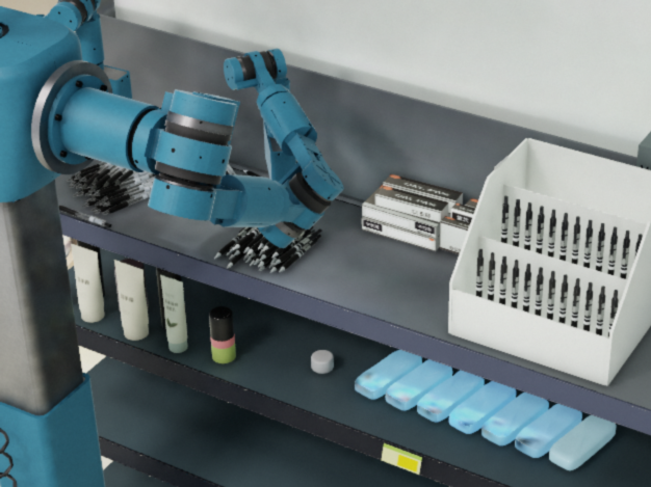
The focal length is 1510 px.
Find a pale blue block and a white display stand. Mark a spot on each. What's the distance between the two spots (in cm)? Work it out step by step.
Pale blue block: pixel (601, 433), depth ≈ 274.6 cm
White display stand: pixel (581, 264), depth ≈ 260.6 cm
Difference in the image plane ≈ 31.5 cm
Depth difference = 274.6 - 260.6 = 14.0 cm
Straight-line distance = sqrt(difference in the image plane^2 + depth difference^2) = sqrt(31.5^2 + 14.0^2) = 34.5 cm
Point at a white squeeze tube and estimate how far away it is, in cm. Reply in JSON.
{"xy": [127, 278], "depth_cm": 296.0}
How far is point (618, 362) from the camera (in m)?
2.486
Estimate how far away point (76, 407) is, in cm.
268.6
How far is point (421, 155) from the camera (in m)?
2.827
